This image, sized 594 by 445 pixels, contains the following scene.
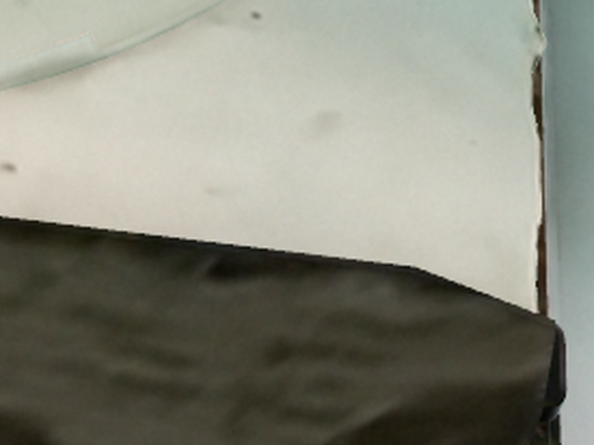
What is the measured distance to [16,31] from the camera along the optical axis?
0.36 m

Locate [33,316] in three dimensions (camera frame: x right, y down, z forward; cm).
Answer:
(-4.1, 1.5, 32.4)

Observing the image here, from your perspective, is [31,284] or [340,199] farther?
[340,199]

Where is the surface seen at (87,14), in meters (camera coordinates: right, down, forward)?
(-0.037, -0.037, 0.366)

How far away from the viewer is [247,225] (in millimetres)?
351

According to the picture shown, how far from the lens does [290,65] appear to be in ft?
1.22

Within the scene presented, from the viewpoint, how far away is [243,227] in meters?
0.35

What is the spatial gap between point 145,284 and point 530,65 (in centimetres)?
9.7

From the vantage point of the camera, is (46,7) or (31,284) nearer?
(31,284)

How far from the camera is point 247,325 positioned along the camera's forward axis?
32.4cm

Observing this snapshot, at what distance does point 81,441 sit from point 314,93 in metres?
0.08

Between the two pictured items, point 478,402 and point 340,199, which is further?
point 340,199

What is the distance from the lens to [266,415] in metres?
0.34

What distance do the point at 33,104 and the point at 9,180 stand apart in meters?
0.02

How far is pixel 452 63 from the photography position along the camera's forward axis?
37.8 cm

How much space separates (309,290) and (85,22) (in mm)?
76

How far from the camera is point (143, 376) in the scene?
1.089 feet

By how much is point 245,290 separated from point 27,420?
46 millimetres

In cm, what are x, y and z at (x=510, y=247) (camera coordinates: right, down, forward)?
(3.6, 0.4, 35.5)

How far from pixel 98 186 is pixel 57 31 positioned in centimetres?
3.1

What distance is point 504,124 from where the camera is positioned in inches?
14.63
